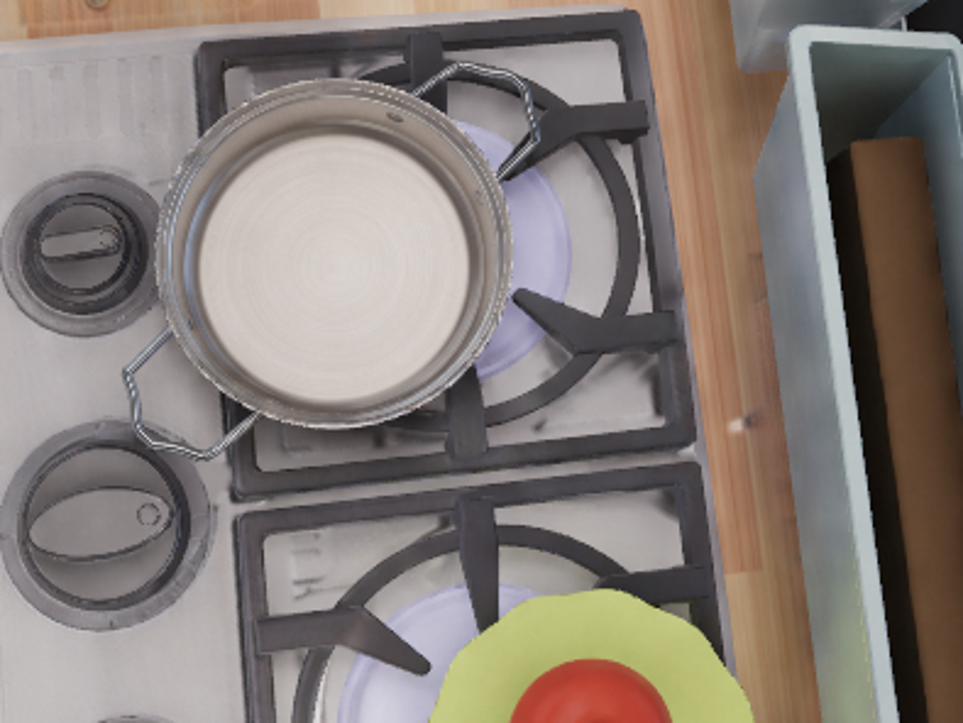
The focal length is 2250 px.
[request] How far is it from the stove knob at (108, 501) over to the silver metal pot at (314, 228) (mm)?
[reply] 95 mm.
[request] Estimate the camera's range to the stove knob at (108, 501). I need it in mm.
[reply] 626 mm.
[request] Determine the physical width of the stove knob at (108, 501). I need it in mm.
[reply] 47 mm.
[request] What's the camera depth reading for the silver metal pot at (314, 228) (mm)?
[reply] 655 mm.
